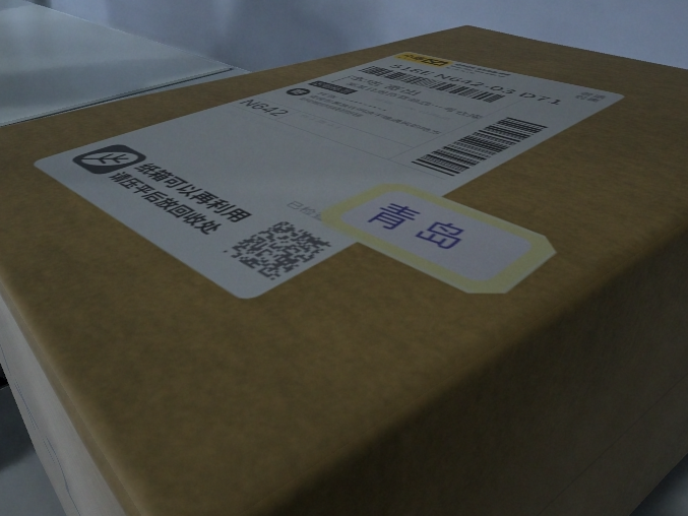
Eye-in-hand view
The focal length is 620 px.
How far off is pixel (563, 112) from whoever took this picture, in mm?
154 millimetres

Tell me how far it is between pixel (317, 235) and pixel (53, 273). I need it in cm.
4.2 centimetres

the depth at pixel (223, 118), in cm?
15.3 centimetres

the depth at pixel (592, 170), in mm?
124 millimetres

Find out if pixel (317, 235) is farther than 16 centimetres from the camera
no

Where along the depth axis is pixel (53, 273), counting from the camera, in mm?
94 millimetres

